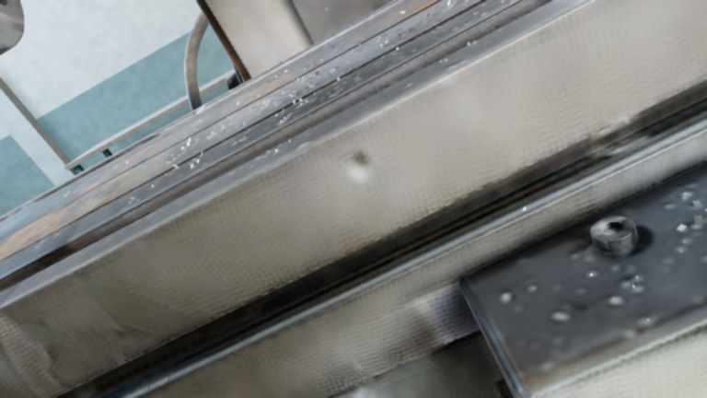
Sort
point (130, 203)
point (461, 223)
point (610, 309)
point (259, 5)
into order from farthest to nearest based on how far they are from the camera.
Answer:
point (259, 5), point (130, 203), point (461, 223), point (610, 309)

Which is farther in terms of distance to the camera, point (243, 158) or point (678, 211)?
point (243, 158)

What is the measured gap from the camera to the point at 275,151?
0.114m

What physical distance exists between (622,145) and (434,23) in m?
0.081

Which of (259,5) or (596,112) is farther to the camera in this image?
(259,5)

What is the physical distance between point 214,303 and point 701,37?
0.449 ft

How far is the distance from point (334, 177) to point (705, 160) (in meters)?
0.097

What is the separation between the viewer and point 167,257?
11.4 cm

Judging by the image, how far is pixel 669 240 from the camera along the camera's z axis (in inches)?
3.93

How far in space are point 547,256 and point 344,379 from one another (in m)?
0.070

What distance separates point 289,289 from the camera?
136 mm

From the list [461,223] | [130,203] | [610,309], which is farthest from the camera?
[130,203]

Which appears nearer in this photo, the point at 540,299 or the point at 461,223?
the point at 540,299

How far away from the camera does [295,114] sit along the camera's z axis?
14.5 cm

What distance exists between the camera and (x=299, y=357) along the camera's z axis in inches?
5.16

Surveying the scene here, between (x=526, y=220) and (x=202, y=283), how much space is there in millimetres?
88

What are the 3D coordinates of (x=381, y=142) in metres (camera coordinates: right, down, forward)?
(0.007, -0.013, 0.106)

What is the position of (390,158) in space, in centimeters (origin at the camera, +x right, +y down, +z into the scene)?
(0.9, -1.0, 10.8)

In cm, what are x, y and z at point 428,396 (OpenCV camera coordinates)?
(2.4, 6.3, 14.3)

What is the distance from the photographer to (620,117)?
111 millimetres

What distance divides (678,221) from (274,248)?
97mm

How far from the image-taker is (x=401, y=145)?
10.7cm

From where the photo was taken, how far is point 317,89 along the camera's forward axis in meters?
0.171
